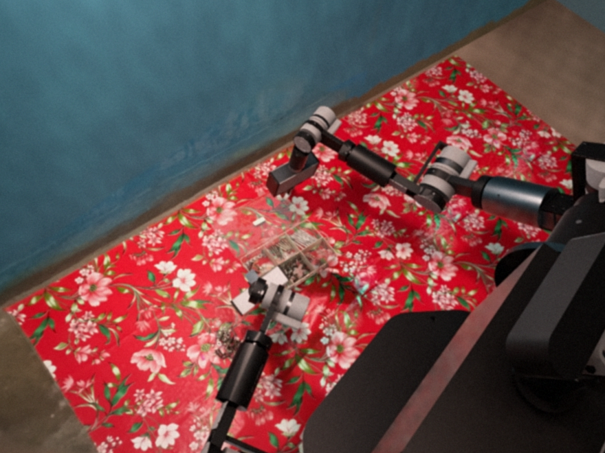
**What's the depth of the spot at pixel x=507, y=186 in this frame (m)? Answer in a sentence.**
The spot at pixel x=507, y=186 sits about 0.974 m away.

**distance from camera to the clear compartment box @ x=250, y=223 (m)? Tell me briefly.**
About 1.422 m from the camera.

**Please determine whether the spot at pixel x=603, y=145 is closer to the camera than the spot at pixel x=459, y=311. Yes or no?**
Yes.

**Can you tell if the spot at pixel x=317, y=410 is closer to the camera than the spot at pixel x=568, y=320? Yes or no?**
No.

